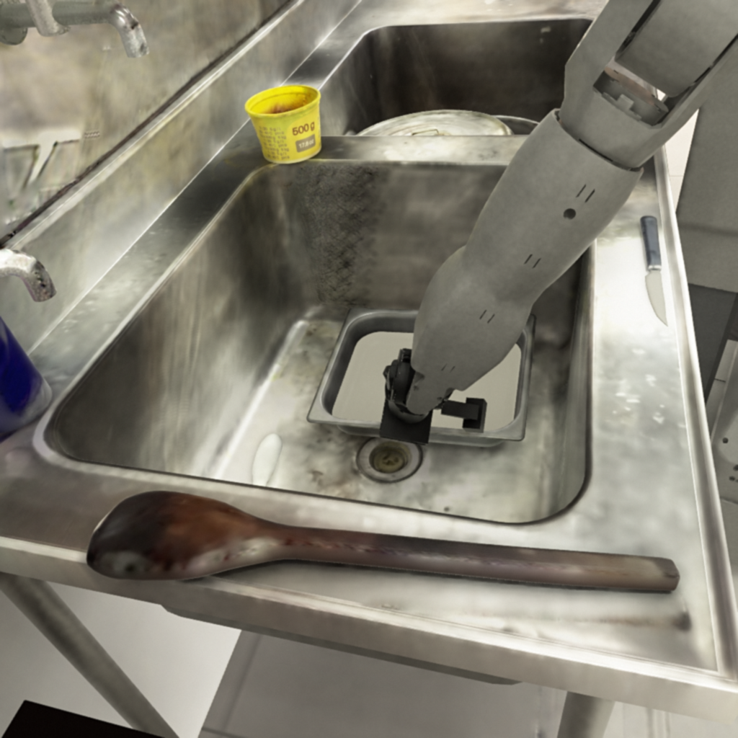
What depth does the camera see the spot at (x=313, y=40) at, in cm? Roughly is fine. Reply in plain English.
Seen from the camera, the spot at (x=313, y=40) lies at a depth of 148 centimeters.

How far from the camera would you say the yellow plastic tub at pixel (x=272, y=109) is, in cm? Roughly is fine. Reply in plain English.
From the lens, the yellow plastic tub at pixel (x=272, y=109) is about 109 centimeters away.

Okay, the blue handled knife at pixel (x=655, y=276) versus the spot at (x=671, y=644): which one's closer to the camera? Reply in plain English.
Of the two, the blue handled knife at pixel (x=655, y=276) and the spot at (x=671, y=644), the one nearest the camera is the spot at (x=671, y=644).

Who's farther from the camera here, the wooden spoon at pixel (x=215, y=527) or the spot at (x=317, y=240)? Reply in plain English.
Of the wooden spoon at pixel (x=215, y=527) and the spot at (x=317, y=240), the one with the larger depth is the spot at (x=317, y=240).

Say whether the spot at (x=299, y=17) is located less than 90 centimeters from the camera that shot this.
no

